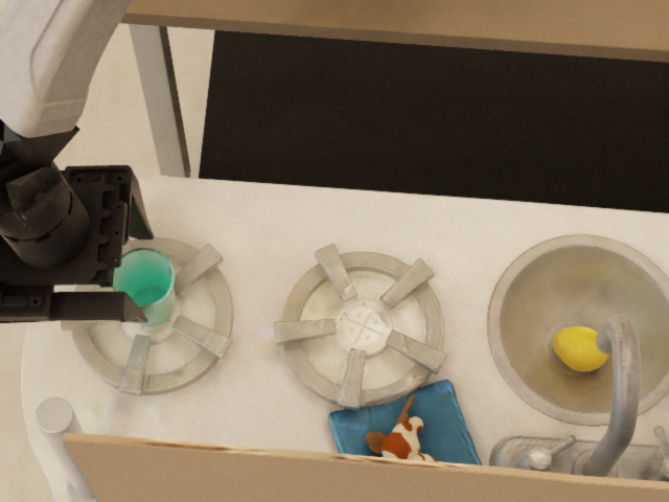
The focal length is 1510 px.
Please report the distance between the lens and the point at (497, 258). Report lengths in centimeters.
around 124.4 cm
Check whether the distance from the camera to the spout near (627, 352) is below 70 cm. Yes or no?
no
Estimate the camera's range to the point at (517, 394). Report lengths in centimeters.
around 120.2 cm
